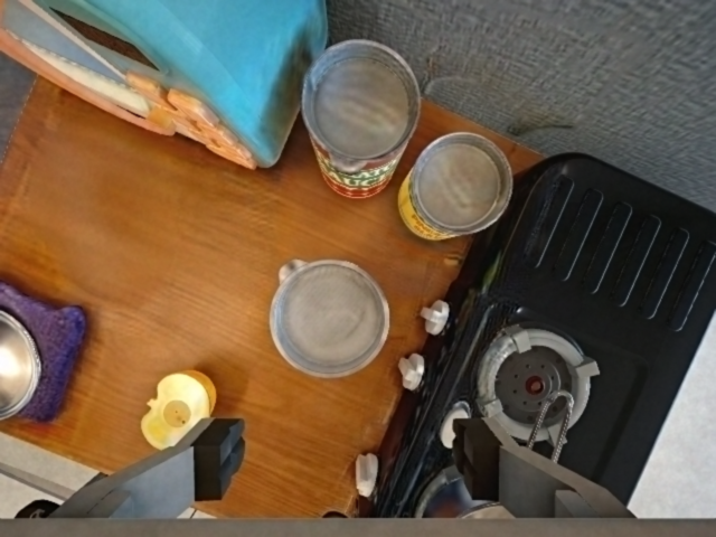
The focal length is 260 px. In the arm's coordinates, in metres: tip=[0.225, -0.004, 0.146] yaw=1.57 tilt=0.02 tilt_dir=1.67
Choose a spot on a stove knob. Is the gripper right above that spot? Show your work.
Stove knob: pixel (413, 375)
Spot straight below the gripper: (350, 336)
Gap right in the picture: about 0.048 m
Gap up in the picture: about -0.021 m
Picture right, in the arm's axes = (cos(yaw), sin(yaw)) = (cos(1.57), sin(1.57)) = (0.001, 1.000)
Picture up, in the arm's axes = (-sin(yaw), cos(yaw)) = (-1.000, 0.001)
Move = gap right * picture right + gap up * picture up = 0.048 * (0.001, 1.000) + (-0.021) * (-1.000, 0.001) = (0.021, 0.048) m
Target = tip + move = (0.225, -0.004) + (0.021, 0.048) = (0.246, 0.044) m
Length of the move = sqrt(0.021^2 + 0.048^2) = 0.052 m
Lined up (within 0.02 m)? 0.052 >= 0.02, so no
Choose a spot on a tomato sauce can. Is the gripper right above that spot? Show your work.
Tomato sauce can: pixel (342, 95)
Spot straight below the gripper: (350, 336)
Gap right in the picture: about -0.005 m
Gap up in the picture: about 0.160 m
Picture right, in the arm's axes = (cos(yaw), sin(yaw)) = (cos(1.57), sin(1.57)) = (0.001, 1.000)
Picture up, in the arm's axes = (-sin(yaw), cos(yaw)) = (-1.000, 0.001)
Move = gap right * picture right + gap up * picture up = -0.005 * (0.001, 1.000) + 0.160 * (-1.000, 0.001) = (-0.160, -0.005) m
Target = tip + move = (0.225, -0.004) + (-0.160, -0.005) = (0.065, -0.009) m
Length of the move = sqrt((-0.160)^2 + (-0.005)^2) = 0.160 m
Lined up (within 0.02 m)? 0.160 >= 0.02, so no
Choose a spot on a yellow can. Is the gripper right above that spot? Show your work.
Yellow can: pixel (429, 197)
Spot straight below the gripper: (350, 336)
Gap right in the picture: about 0.053 m
Gap up in the picture: about 0.110 m
Picture right, in the arm's axes = (cos(yaw), sin(yaw)) = (cos(1.57), sin(1.57)) = (0.001, 1.000)
Picture up, in the arm's axes = (-sin(yaw), cos(yaw)) = (-1.000, 0.001)
Move = gap right * picture right + gap up * picture up = 0.053 * (0.001, 1.000) + 0.110 * (-1.000, 0.001) = (-0.110, 0.053) m
Target = tip + move = (0.225, -0.004) + (-0.110, 0.053) = (0.115, 0.049) m
Length of the move = sqrt((-0.110)^2 + 0.053^2) = 0.122 m
Lined up (within 0.02 m)? 0.122 >= 0.02, so no
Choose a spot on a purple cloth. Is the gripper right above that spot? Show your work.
Purple cloth: pixel (59, 327)
Spot straight below the gripper: (350, 336)
Gap right in the picture: about -0.235 m
Gap up in the picture: about 0.012 m
Picture right, in the arm's axes = (cos(yaw), sin(yaw)) = (cos(1.57), sin(1.57)) = (0.001, 1.000)
Picture up, in the arm's axes = (-sin(yaw), cos(yaw)) = (-1.000, 0.001)
Move = gap right * picture right + gap up * picture up = -0.235 * (0.001, 1.000) + 0.012 * (-1.000, 0.001) = (-0.012, -0.235) m
Target = tip + move = (0.225, -0.004) + (-0.012, -0.235) = (0.213, -0.239) m
Length of the move = sqrt((-0.012)^2 + (-0.235)^2) = 0.235 m
Lined up (within 0.02 m)? 0.235 >= 0.02, so no
